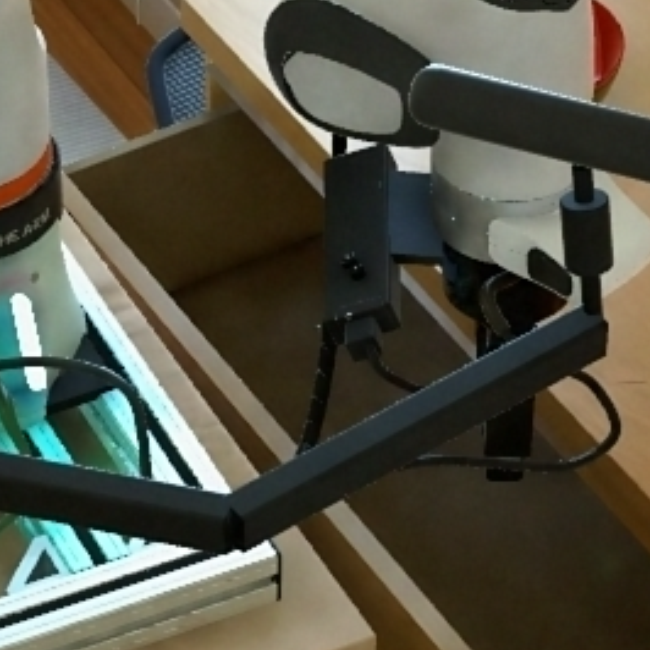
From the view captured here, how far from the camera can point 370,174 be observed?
7.240 feet

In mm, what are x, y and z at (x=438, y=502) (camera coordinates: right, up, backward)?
(76, -118, -2606)

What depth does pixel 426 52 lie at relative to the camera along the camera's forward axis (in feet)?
6.836

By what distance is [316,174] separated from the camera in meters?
2.590

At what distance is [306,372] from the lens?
2.699 metres

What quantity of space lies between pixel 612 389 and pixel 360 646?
0.240 m

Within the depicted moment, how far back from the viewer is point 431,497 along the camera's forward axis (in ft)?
8.560

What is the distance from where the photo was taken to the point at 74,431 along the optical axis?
2.376 metres

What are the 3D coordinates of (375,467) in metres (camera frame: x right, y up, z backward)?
(0.024, -0.067, -1.847)

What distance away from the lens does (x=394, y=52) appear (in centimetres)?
208.4

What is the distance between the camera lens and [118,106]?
3.808 metres

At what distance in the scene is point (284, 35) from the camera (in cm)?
211.2

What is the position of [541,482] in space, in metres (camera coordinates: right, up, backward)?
(0.145, -0.106, -2.620)
